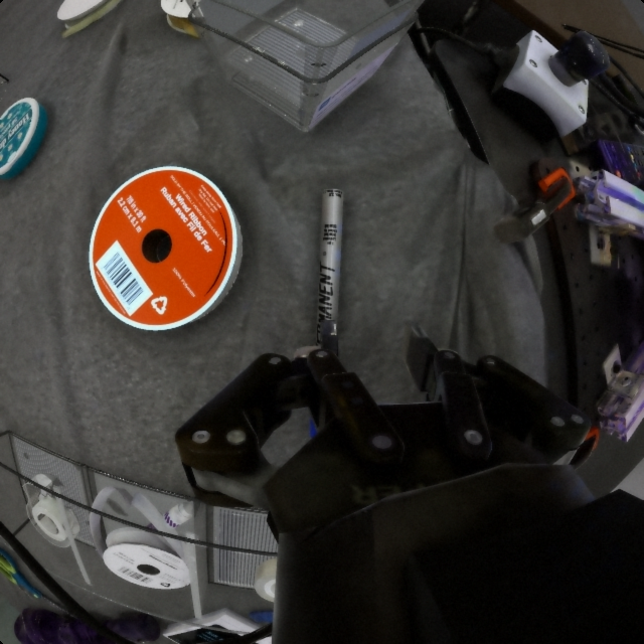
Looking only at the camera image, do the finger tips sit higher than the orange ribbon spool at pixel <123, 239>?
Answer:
No.
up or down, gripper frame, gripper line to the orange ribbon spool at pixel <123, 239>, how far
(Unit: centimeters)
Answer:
The orange ribbon spool at pixel <123, 239> is 6.0 centimetres up.
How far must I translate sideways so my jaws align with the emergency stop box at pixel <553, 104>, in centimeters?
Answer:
Just about 16.2 centimetres right.
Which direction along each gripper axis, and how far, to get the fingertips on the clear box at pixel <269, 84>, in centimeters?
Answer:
Estimate: 5.6 centimetres left, 14.6 centimetres up and 2.2 centimetres forward.
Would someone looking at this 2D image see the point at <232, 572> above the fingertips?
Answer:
No.
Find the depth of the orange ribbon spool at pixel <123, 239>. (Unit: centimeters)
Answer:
The camera is 15.9 centimetres from the orange ribbon spool at pixel <123, 239>.
